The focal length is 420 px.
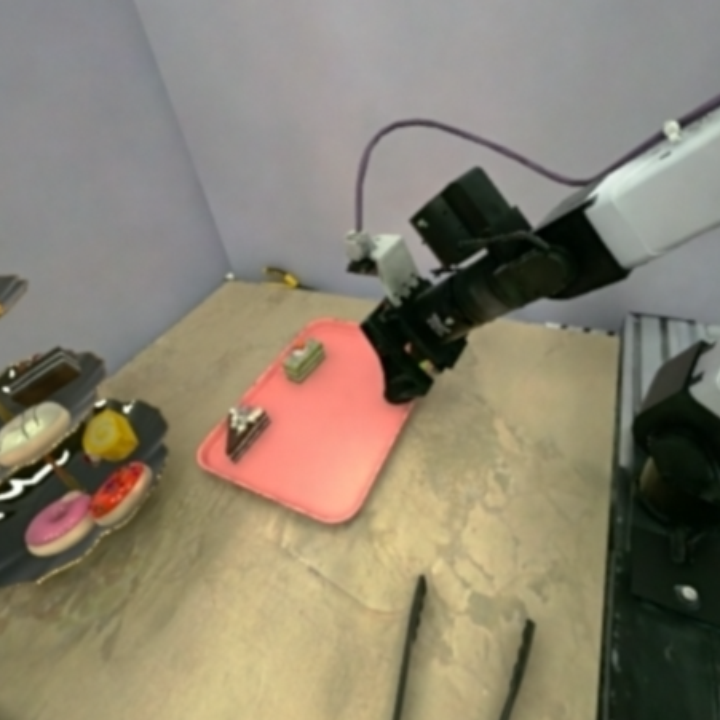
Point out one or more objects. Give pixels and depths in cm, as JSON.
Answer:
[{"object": "dark striped chocolate cake", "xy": [39, 388], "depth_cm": 44.1}, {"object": "pink donut", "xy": [69, 524], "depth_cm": 42.8}]

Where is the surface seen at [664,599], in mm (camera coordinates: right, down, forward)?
(231, 180, 343)

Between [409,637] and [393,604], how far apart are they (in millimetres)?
47

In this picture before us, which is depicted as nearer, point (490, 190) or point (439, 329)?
point (490, 190)

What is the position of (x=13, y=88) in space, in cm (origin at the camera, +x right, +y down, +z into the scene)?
(-44.3, -34.9, 50.2)

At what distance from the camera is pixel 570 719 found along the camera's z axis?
1.013 feet

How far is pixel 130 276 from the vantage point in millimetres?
698

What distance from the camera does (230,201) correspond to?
0.789 m

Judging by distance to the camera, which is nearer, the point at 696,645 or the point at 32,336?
the point at 696,645

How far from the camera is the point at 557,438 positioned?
1.572ft

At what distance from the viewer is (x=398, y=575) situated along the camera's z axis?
1.287 feet

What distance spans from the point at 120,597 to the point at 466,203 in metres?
0.480

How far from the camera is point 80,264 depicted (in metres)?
0.620

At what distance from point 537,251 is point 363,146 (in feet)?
1.360

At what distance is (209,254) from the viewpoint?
847 mm

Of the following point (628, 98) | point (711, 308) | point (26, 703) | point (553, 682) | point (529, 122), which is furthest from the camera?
point (711, 308)

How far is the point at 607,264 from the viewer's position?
0.915 feet

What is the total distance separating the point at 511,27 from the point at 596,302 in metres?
0.367
